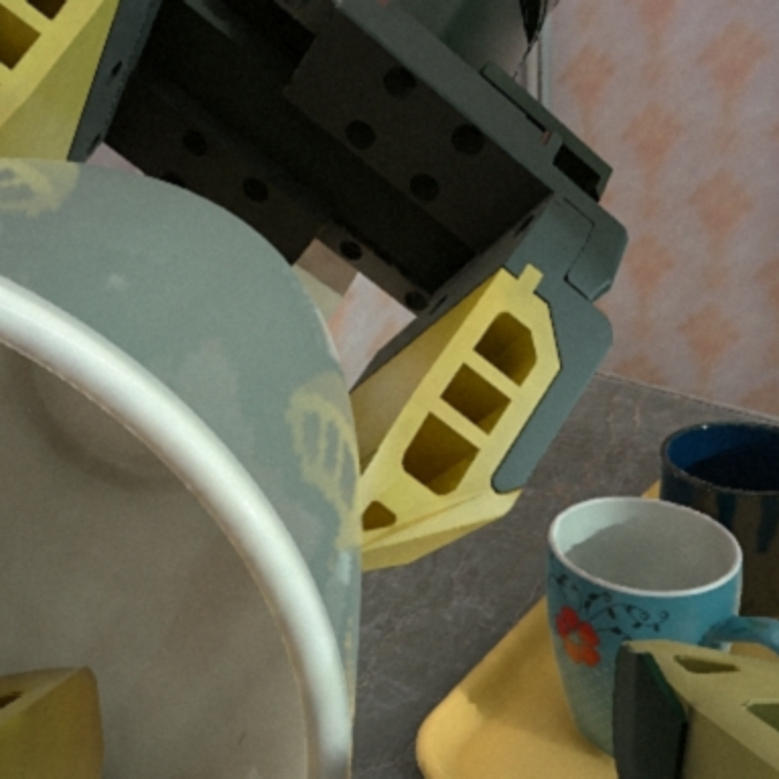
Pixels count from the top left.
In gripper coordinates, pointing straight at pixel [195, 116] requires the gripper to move up.
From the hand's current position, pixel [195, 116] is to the left.
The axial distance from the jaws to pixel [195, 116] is 10.8 centimetres.
